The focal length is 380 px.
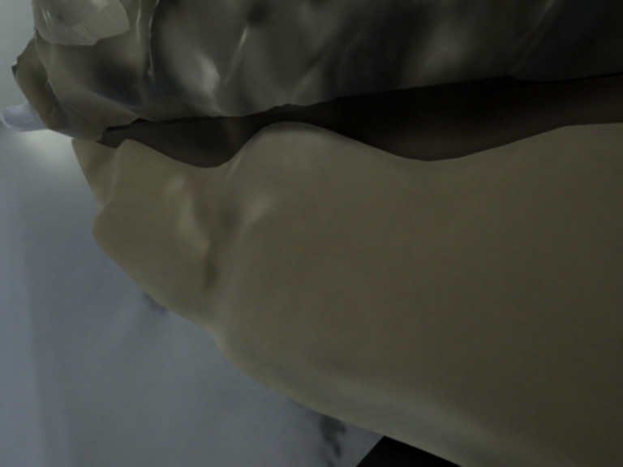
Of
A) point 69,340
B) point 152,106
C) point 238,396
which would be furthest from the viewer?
point 69,340

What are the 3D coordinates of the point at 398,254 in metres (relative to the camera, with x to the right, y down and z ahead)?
(0.027, 0.007, 0.116)

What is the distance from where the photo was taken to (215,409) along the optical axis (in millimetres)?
598

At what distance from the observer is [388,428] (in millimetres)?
103

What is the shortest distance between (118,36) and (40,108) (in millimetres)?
122

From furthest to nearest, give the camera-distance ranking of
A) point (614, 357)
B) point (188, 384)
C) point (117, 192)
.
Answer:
point (188, 384)
point (117, 192)
point (614, 357)

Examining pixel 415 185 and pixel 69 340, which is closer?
pixel 415 185

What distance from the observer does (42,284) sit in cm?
107.5

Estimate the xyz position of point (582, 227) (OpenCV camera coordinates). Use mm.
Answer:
(63, -1, 87)

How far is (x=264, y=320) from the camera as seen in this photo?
0.12 m

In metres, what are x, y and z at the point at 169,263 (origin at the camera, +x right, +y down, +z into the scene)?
(-0.087, 0.018, 0.229)

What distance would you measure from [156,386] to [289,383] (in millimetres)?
671

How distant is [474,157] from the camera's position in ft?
0.37

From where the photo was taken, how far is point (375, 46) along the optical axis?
0.13 metres

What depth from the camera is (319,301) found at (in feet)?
0.38

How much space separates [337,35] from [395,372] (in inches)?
4.26

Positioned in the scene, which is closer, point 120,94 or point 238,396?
point 120,94

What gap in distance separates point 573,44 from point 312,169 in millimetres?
82

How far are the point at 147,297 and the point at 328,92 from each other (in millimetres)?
831

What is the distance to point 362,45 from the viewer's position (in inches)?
5.00

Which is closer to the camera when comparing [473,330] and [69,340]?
[473,330]

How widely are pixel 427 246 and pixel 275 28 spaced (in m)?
0.10

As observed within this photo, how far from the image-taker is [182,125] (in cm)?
20.3
